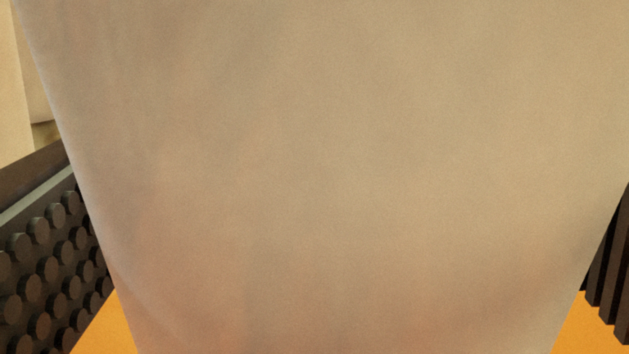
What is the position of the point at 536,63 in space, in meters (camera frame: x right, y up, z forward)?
(0.015, 0.008, 0.034)

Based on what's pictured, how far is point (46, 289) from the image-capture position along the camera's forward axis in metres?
0.062

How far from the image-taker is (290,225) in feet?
0.132

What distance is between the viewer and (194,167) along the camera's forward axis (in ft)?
0.131

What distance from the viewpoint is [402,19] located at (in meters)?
0.031

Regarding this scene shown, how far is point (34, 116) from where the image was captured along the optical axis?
354 millimetres

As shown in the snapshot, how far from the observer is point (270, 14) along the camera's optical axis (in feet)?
0.104

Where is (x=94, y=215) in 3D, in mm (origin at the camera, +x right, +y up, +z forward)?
(-24, -4, 56)

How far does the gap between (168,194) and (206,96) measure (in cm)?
1.1

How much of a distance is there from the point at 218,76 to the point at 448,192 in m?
0.019

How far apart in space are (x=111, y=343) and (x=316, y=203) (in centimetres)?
15.3

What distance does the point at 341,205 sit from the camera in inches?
1.52

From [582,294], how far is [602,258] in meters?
0.128

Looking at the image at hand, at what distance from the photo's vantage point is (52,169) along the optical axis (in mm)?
68

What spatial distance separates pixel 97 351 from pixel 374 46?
16.4 centimetres

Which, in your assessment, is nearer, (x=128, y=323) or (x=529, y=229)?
(x=529, y=229)

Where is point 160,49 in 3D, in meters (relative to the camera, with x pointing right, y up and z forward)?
(-0.011, 0.009, 0.035)

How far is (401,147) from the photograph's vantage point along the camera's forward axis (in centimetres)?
3.6

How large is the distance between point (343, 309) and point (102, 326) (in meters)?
0.154

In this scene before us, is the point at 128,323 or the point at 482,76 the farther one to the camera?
the point at 128,323
